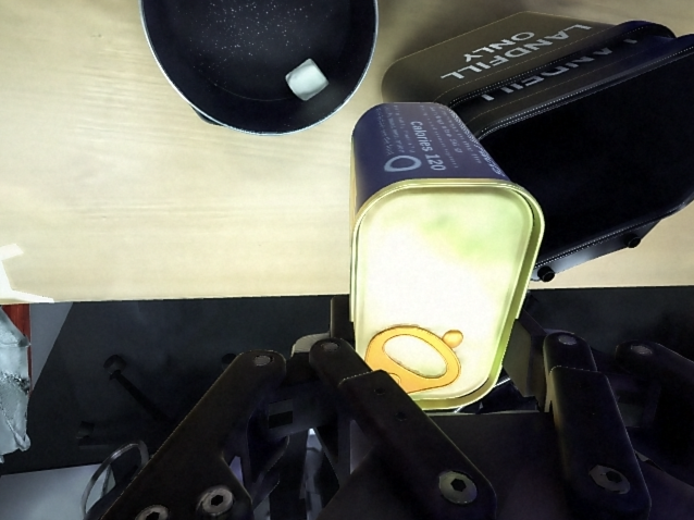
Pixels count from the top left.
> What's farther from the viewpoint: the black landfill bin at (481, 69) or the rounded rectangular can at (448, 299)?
the black landfill bin
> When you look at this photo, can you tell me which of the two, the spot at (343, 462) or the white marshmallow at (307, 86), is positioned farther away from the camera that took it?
the white marshmallow at (307, 86)
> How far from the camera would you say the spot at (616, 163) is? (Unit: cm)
34.9 cm
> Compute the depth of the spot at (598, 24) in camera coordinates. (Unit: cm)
29.8 cm
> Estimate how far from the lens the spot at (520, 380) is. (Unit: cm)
13.9 cm
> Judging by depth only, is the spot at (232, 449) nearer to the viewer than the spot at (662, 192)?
yes
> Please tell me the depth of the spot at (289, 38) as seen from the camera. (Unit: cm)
37.2 cm
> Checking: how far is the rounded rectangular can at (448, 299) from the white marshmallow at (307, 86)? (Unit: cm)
29.8 cm
